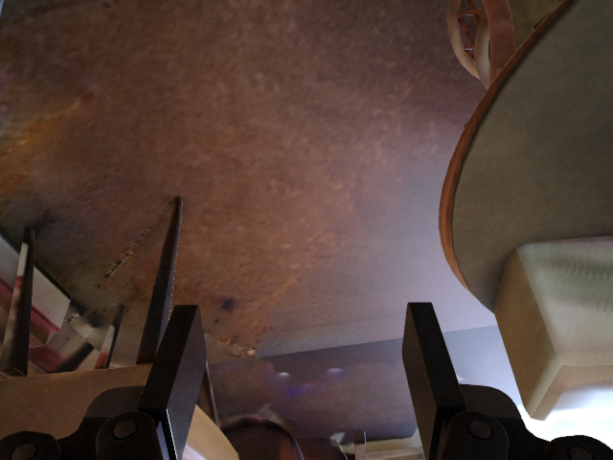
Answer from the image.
### After going 0.5 m forward, am I still short of pixel (x=547, y=203)? Format: JSON
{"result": false}

### is the gripper right of pixel (x=501, y=220)
Format: JSON
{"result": false}

### Advance the TCP 0.1 m along its approach direction: would it remain short of pixel (x=501, y=220)? Format: JSON
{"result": true}

### How much lateral travel brings the tool tip in line with pixel (x=531, y=164)? Answer in m. Format: JSON Use signs: + is right.
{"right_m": 0.16}

### Does pixel (x=547, y=203) appear on the left or right relative to the tool tip? Format: JSON
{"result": "right"}

